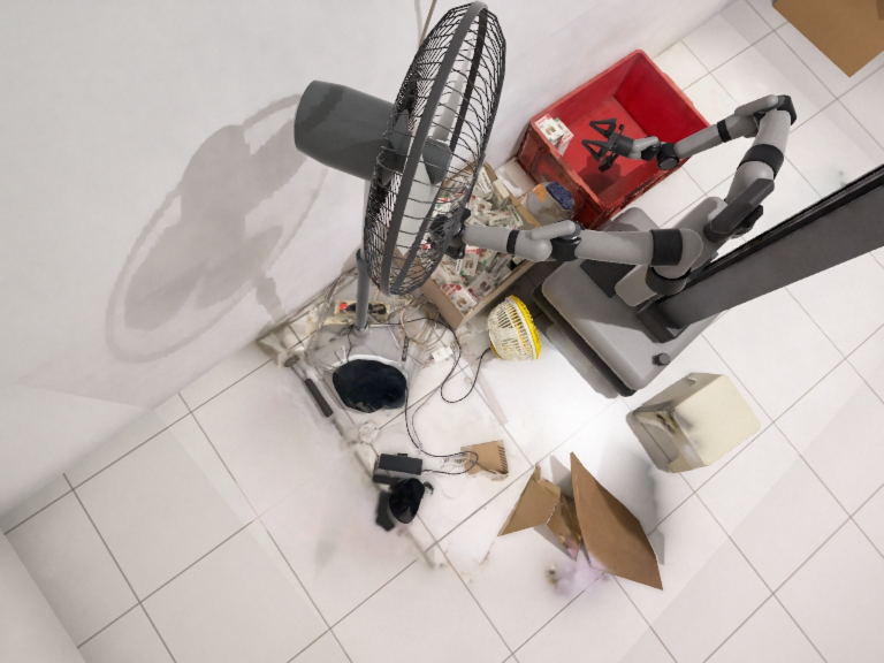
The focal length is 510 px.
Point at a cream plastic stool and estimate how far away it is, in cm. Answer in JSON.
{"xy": [706, 429], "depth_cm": 159.3}
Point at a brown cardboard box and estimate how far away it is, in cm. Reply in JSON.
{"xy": [457, 317], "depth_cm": 163.3}
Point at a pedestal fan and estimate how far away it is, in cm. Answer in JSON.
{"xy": [334, 115], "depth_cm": 66.9}
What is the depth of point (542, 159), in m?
1.81
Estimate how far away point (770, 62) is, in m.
2.18
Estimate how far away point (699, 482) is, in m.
1.75
